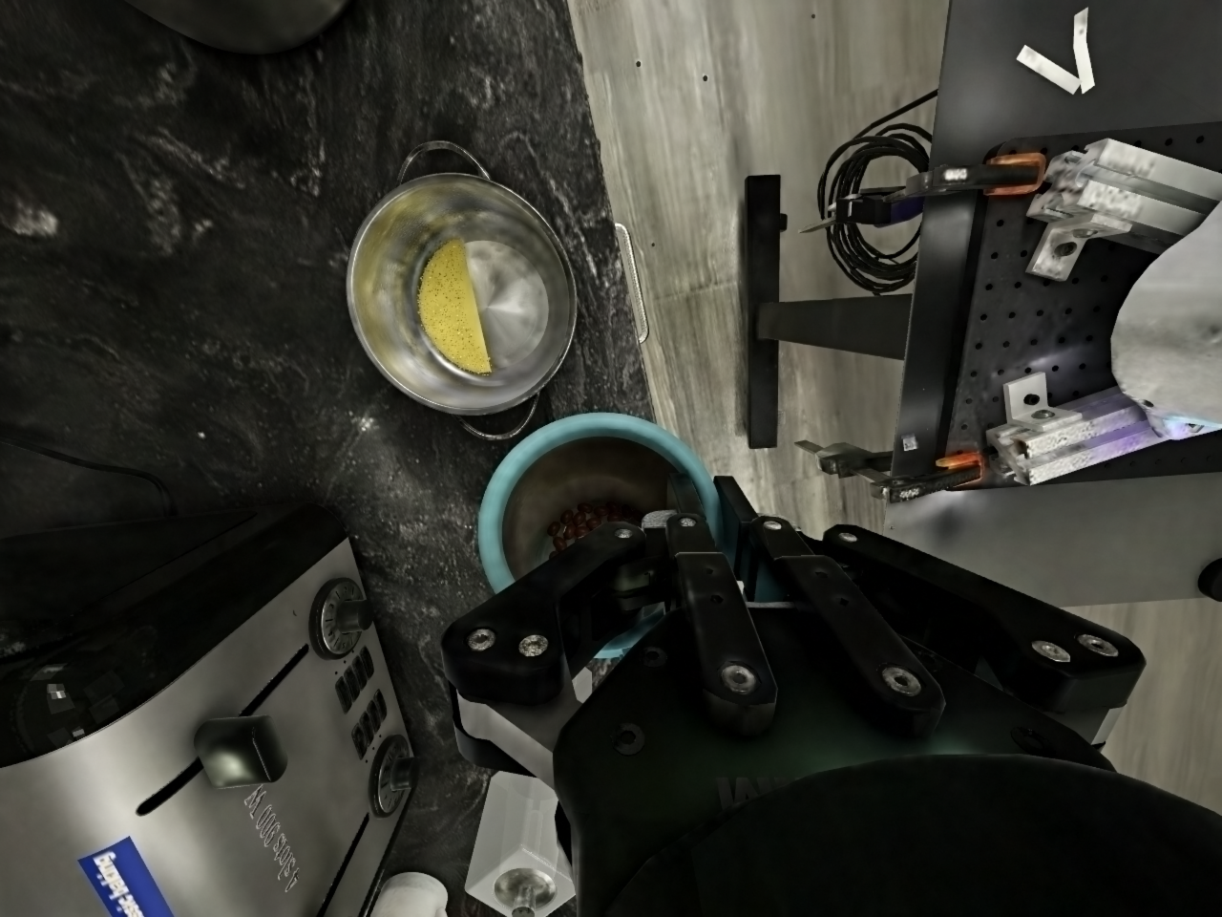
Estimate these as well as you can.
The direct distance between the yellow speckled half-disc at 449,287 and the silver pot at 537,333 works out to 6cm.
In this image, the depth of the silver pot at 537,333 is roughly 30cm.
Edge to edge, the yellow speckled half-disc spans 4cm.
